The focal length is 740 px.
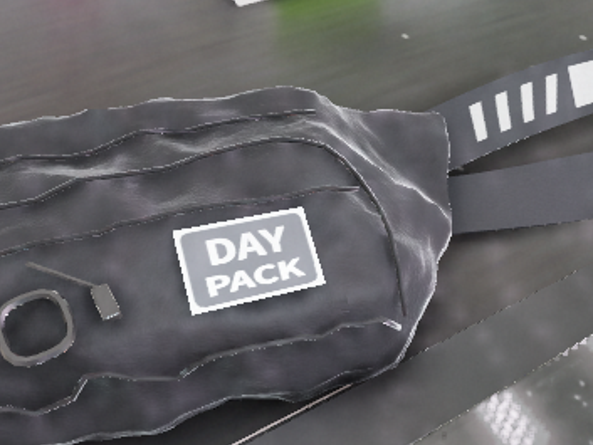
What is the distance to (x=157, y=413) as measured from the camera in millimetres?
278

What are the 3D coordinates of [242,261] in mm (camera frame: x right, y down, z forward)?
(-19, 14, 270)

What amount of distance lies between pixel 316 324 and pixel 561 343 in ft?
0.388

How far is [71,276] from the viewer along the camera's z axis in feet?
0.889

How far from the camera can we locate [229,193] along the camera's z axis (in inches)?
11.60

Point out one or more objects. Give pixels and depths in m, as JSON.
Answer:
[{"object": "black waist bag", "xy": [308, 230], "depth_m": 0.279}]

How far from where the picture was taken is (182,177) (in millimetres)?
308

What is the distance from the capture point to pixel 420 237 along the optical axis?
310 millimetres

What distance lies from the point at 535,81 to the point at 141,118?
20.7 centimetres

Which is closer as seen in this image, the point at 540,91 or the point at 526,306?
the point at 526,306

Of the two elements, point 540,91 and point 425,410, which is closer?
point 425,410

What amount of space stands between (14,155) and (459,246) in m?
0.203

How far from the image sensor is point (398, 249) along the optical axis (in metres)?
0.288

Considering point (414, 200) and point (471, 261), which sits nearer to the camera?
point (414, 200)

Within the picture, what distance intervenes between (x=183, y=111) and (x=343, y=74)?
131 mm

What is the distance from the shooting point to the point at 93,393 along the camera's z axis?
0.272 metres

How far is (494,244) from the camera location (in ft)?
1.155

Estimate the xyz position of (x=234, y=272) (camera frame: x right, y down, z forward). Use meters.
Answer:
(-0.022, 0.018, 0.267)
